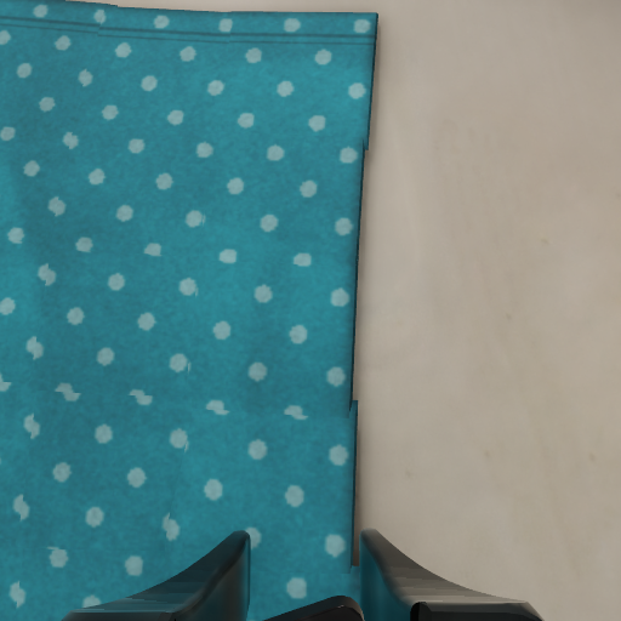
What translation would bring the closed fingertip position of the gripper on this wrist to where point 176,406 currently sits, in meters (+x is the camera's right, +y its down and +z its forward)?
(-0.060, -0.038, 0.055)

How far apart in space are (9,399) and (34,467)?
35 millimetres

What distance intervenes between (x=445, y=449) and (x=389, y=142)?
148mm

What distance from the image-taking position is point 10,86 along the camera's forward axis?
21.1cm

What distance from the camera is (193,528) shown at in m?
0.170

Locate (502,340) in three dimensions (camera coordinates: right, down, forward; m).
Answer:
(0.087, 0.014, 0.178)

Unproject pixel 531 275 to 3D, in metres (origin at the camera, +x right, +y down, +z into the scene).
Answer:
(0.102, -0.016, 0.181)

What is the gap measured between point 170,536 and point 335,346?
0.362 feet

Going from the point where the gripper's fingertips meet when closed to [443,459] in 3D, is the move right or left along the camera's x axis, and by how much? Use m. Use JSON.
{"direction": "right", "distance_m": 0.060}

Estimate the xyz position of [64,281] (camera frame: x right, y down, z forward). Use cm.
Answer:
(-12.1, -1.4, 19.3)

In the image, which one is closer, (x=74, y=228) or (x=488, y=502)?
(x=488, y=502)

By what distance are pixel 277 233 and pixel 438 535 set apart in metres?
0.153

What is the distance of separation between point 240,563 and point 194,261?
0.425 ft

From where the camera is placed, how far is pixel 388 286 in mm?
185

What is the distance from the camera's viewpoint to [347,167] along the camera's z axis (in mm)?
189

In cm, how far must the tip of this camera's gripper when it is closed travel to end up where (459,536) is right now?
8.0

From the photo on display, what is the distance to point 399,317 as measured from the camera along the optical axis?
0.600 feet

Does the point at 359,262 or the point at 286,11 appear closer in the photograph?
the point at 359,262

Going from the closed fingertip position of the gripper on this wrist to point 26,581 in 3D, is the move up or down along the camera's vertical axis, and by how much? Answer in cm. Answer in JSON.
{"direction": "down", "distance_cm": 3.9}

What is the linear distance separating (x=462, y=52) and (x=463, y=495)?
213 millimetres

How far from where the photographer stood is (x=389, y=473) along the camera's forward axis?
174 millimetres

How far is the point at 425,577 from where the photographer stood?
87 millimetres

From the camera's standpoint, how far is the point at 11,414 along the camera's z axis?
0.611 feet

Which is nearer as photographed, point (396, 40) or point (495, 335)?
point (495, 335)

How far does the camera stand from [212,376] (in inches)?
7.12
